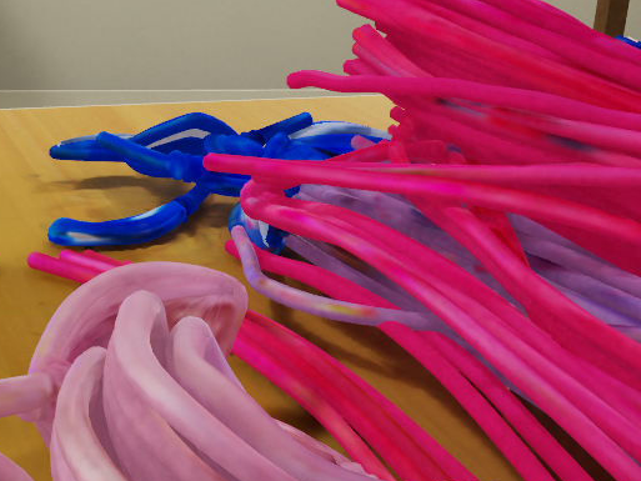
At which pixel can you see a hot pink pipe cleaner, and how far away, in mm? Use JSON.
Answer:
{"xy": [332, 425], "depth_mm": 302}

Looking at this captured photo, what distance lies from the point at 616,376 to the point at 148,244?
220 millimetres

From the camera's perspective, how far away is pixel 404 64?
0.384m

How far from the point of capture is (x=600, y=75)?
347 mm

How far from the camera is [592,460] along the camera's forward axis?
0.306m

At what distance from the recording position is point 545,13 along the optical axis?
38.6 cm

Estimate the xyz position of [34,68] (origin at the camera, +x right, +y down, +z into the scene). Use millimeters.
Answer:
(-612, -369, 2397)

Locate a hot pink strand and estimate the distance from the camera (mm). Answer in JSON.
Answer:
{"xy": [511, 340], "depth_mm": 280}

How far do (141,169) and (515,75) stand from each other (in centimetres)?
19.6

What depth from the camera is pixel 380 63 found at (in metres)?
0.393

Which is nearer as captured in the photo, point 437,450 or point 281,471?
point 281,471

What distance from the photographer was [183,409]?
0.190m

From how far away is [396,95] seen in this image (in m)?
0.384

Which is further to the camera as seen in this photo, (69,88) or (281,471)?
(69,88)

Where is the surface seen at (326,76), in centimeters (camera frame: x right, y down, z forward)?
(0.2, -5.7, 39.7)

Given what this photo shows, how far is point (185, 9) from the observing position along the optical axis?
8.071 feet

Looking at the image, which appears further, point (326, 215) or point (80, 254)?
point (80, 254)

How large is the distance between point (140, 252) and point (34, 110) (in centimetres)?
23.9

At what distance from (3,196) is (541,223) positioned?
23.9 centimetres
